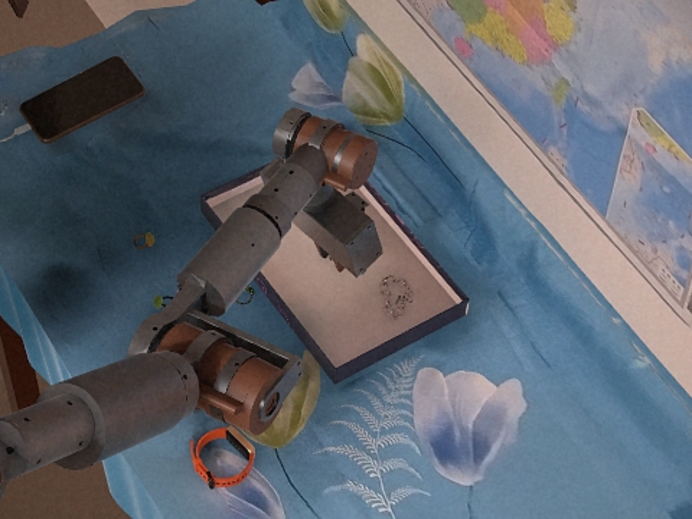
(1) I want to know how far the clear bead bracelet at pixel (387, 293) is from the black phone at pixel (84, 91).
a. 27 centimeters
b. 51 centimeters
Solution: b.
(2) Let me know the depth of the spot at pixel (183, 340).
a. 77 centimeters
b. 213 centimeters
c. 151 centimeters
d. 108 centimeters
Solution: c.
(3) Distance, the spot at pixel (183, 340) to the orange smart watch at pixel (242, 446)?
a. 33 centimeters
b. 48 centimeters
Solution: a.
